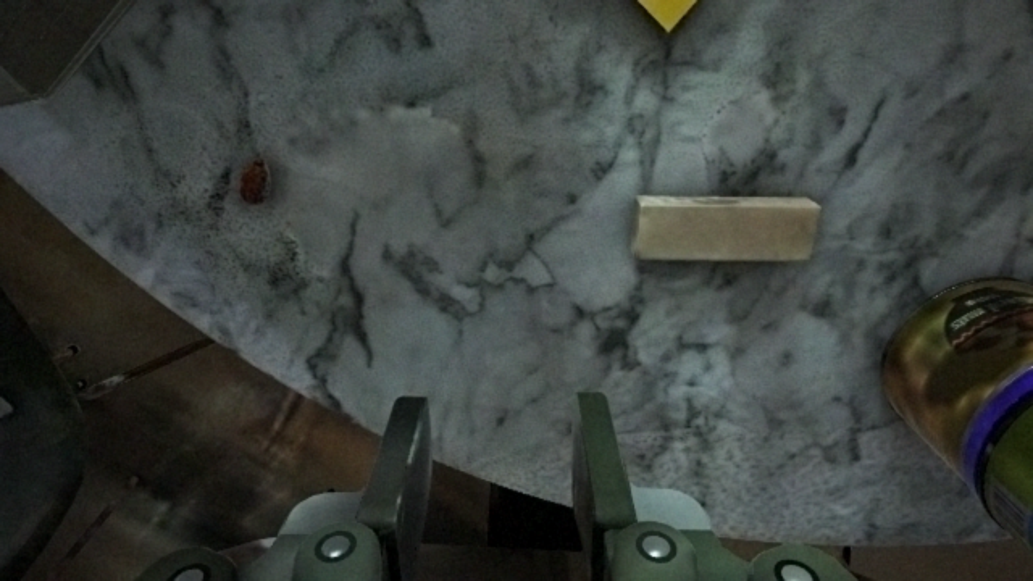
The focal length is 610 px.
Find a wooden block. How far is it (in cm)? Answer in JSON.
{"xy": [680, 239], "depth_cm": 26.1}
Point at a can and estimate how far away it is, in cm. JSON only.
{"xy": [980, 328], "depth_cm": 25.6}
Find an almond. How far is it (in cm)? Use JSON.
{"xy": [259, 183], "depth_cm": 26.0}
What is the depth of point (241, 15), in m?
0.241
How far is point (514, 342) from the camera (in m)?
0.299
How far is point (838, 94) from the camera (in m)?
0.251
